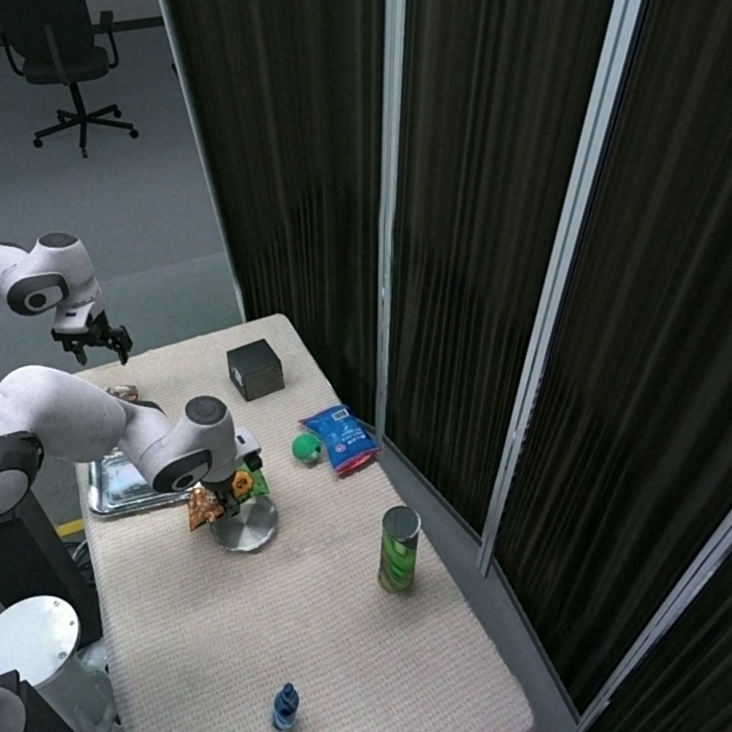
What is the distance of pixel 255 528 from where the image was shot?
4.522 ft

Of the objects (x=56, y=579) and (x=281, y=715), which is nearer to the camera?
(x=281, y=715)

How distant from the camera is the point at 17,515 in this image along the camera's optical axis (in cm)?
140.4

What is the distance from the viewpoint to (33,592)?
158.2 centimetres

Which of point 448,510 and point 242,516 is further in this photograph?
point 448,510

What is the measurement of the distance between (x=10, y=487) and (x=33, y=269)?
0.646m

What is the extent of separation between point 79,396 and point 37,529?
83.8 centimetres

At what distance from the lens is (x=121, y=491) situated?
4.735 ft

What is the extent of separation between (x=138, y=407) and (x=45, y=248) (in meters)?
0.385

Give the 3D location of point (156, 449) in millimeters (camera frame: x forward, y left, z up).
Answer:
(1095, 350, -140)

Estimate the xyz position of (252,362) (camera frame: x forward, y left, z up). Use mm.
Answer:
(1606, 280, 8)

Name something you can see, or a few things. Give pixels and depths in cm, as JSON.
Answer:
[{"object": "black box", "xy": [250, 375], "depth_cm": 158.5}, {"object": "blue bottle", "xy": [286, 709], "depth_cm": 104.3}, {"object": "green ball", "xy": [310, 442], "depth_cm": 147.4}, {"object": "green chip can", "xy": [390, 569], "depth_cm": 122.4}]

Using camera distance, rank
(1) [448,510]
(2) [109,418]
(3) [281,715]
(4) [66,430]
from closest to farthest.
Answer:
1. (4) [66,430]
2. (2) [109,418]
3. (3) [281,715]
4. (1) [448,510]

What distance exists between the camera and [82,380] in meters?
0.880

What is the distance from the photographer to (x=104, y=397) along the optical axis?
0.901 metres

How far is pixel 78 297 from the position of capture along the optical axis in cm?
132.7

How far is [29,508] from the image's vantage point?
4.879 ft

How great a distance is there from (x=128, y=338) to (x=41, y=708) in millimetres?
739
